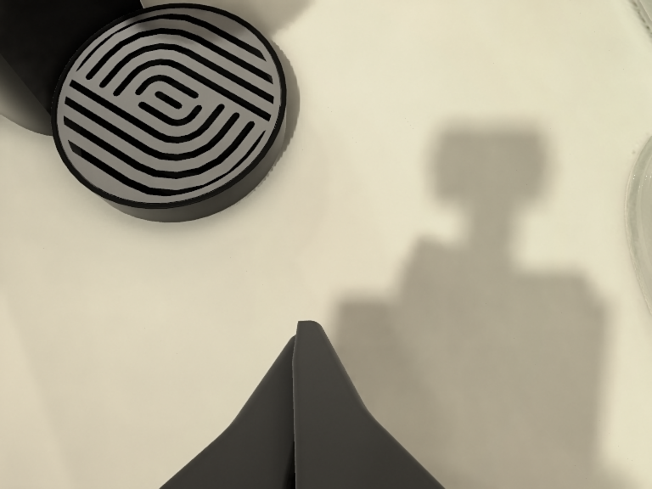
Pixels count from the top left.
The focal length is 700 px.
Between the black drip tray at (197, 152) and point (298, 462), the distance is 28.9 cm.
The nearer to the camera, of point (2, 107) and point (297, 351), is point (297, 351).
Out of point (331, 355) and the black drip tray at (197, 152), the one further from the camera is the black drip tray at (197, 152).
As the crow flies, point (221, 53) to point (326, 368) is 29.9 cm.
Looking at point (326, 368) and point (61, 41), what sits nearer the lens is point (326, 368).
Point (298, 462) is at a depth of 6.1 cm.
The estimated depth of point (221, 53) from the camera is 35.6 cm.
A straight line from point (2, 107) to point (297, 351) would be 29.5 cm long.
